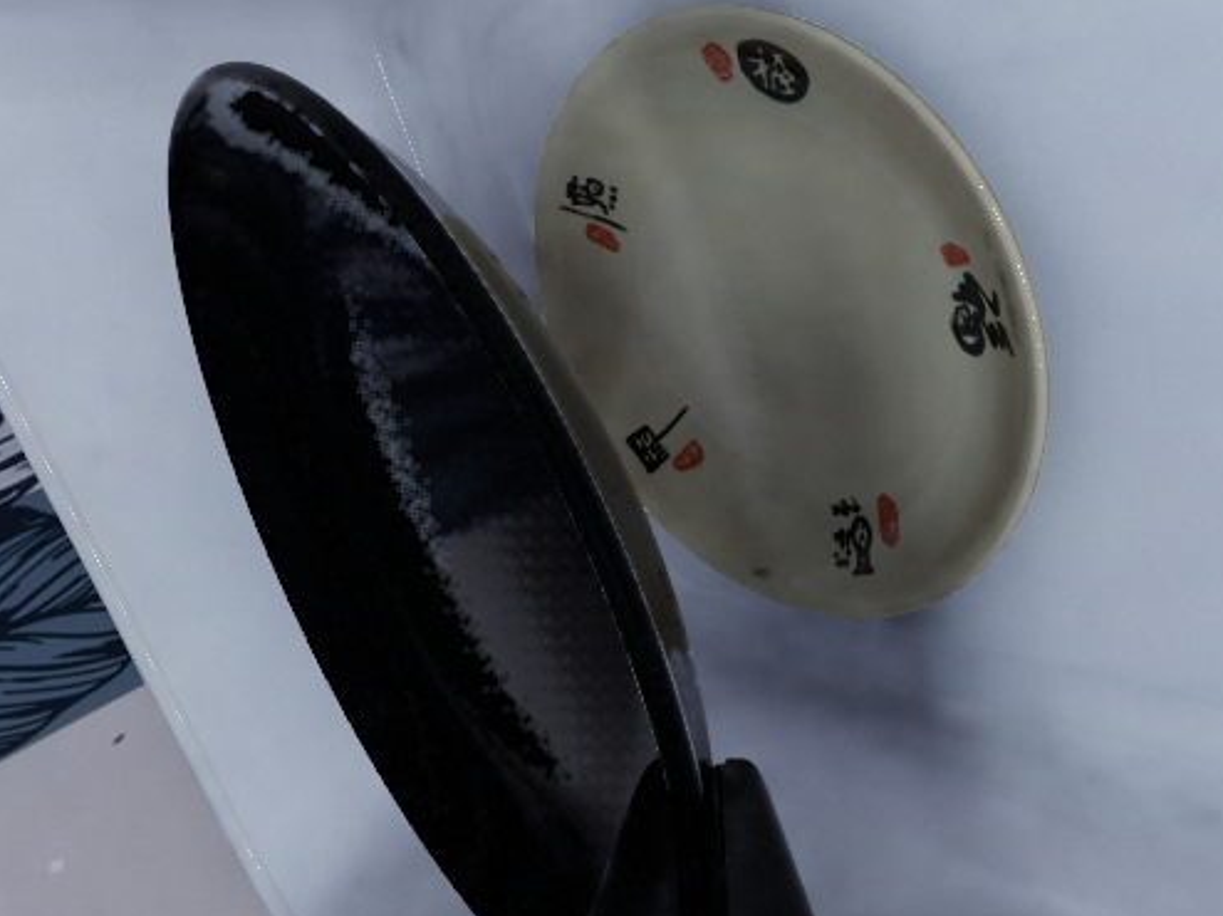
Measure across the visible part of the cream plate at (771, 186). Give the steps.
True span ≈ 14.4 cm
Edges: (643, 21), (950, 594)
Span in the image = sqrt((950 - 643)^2 + (594 - 21)^2) = 650 px
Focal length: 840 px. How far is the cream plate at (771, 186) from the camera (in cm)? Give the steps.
Distance = focal length * true span / span in the image = 840 * 14.4 / 650 = 18.6 cm
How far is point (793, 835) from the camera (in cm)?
22.3
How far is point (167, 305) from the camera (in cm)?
24.8
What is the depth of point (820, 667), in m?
0.26
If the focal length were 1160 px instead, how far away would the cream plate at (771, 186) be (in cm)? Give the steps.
Distance = focal length * true span / span in the image = 1160 * 14.4 / 650 = 25.7 cm
